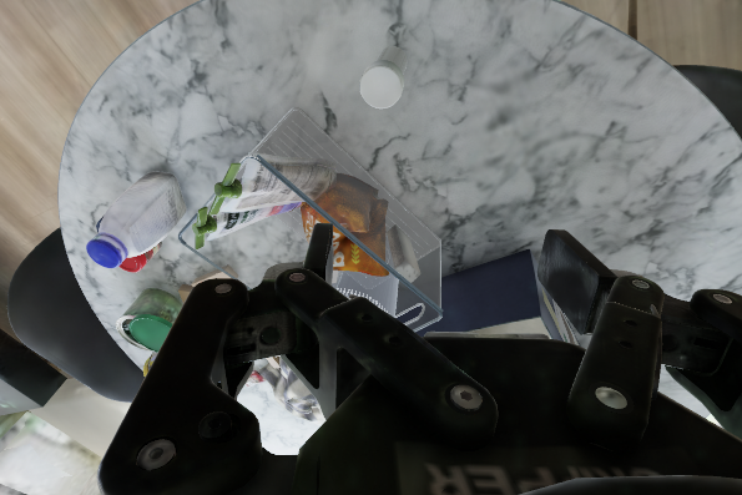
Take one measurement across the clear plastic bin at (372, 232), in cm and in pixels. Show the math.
Real span ≈ 24.3 cm
Edges: (263, 138), (441, 296)
Span in the image = √((441 − 263)² + (296 − 138)²) = 238 px
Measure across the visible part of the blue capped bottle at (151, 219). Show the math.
Real span ≈ 7.0 cm
Edges: (124, 192), (166, 234)
Span in the image = √((166 − 124)² + (234 − 192)²) = 59 px
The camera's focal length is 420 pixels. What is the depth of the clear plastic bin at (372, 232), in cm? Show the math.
Depth = focal length × real span / span in the image = 420 × 24.3 / 238 = 42.9 cm
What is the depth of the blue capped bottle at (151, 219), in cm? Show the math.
Depth = focal length × real span / span in the image = 420 × 7.0 / 59 = 49.8 cm
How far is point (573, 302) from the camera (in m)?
0.139
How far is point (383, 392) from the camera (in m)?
0.081
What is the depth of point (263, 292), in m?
0.117
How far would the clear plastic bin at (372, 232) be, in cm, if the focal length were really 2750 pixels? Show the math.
Depth = focal length × real span / span in the image = 2750 × 24.3 / 238 = 280.8 cm
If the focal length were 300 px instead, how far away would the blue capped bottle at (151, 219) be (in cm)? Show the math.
Depth = focal length × real span / span in the image = 300 × 7.0 / 59 = 35.6 cm
